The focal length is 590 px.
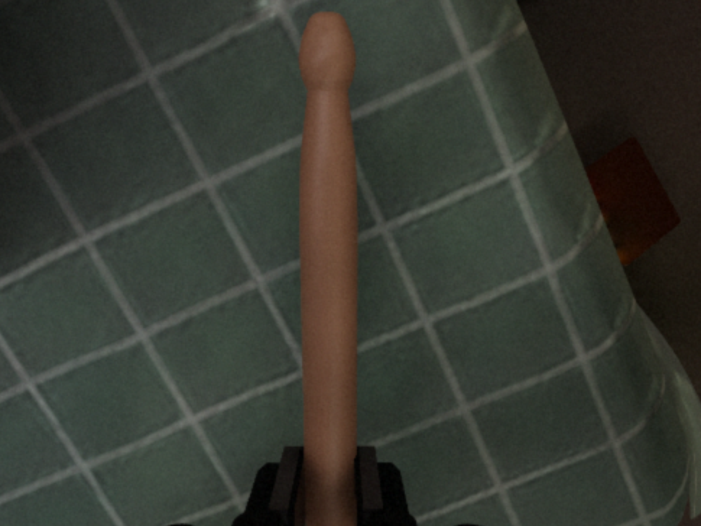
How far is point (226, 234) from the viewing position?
20.6cm

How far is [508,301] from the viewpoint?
21.6cm

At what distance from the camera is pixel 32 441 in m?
0.227

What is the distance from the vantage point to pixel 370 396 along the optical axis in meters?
0.225

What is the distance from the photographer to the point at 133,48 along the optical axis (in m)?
0.188

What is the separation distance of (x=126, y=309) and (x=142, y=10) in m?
0.103

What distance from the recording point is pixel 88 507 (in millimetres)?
236

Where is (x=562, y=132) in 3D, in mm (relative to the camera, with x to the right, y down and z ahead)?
(78, -48, 214)

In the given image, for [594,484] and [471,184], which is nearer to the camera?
[471,184]

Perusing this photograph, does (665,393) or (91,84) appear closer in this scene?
(91,84)

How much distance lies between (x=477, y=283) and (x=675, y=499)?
0.423 ft

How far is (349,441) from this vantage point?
0.557 ft

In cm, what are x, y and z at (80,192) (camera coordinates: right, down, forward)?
(-9.3, -2.4, 20.1)

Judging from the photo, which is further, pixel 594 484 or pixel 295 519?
pixel 594 484

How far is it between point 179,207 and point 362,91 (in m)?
0.074

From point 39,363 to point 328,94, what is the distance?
15.5 cm

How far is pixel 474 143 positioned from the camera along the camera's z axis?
0.654 ft
